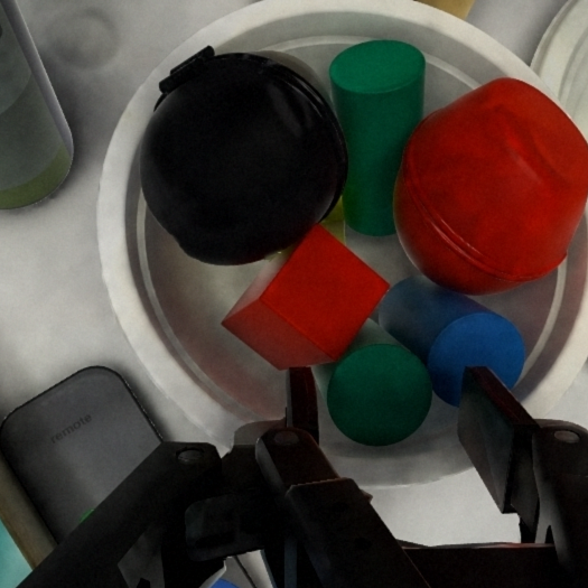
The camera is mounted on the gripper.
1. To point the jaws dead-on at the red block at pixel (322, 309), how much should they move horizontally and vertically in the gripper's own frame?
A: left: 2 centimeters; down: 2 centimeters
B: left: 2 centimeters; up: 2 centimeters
B
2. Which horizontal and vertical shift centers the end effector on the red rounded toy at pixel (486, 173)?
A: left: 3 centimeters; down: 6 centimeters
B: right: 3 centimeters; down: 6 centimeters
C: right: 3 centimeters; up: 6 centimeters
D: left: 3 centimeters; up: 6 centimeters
C
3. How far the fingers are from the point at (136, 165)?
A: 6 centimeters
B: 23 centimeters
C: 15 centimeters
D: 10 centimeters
D
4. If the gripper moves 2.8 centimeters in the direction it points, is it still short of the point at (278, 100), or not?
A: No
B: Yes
A
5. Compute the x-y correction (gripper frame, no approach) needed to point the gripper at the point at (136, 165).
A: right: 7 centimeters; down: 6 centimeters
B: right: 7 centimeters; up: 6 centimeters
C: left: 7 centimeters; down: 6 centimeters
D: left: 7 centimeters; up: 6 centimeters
D
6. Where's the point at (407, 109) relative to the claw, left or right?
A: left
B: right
B
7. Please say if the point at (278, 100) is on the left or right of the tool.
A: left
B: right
A
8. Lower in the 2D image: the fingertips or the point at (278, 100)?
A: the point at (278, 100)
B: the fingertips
B
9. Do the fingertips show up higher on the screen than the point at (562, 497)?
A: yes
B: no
A
